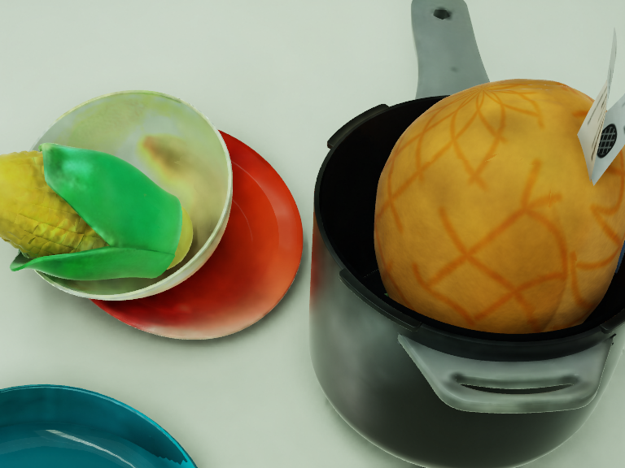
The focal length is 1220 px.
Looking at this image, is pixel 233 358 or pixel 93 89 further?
pixel 93 89

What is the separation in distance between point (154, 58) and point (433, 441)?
8.93 inches

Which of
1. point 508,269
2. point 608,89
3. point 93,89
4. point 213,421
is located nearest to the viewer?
point 608,89

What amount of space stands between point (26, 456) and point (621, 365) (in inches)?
8.87

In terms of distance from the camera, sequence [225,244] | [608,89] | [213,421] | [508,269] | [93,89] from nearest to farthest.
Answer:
[608,89]
[508,269]
[213,421]
[225,244]
[93,89]

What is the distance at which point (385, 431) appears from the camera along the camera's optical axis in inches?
15.97

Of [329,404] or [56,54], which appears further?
[56,54]

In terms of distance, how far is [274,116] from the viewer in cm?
52.2

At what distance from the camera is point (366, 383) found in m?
0.395

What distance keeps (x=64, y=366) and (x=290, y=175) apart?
127 millimetres

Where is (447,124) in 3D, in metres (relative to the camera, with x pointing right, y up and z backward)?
(0.042, 0.034, -0.383)

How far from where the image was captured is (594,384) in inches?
14.00

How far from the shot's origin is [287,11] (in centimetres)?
56.2

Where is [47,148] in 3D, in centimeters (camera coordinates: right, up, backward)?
(-8.8, 2.9, -40.5)

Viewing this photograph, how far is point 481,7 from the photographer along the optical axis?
582 millimetres

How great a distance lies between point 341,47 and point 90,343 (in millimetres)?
191

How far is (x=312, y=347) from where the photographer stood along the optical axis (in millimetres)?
428

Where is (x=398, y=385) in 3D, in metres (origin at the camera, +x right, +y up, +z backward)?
(0.027, -0.048, -0.385)

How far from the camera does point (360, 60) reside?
21.64 inches

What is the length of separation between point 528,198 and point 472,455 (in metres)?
0.091

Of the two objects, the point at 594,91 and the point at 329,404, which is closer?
the point at 329,404

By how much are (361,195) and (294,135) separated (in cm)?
8.2

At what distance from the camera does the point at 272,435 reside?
432 mm
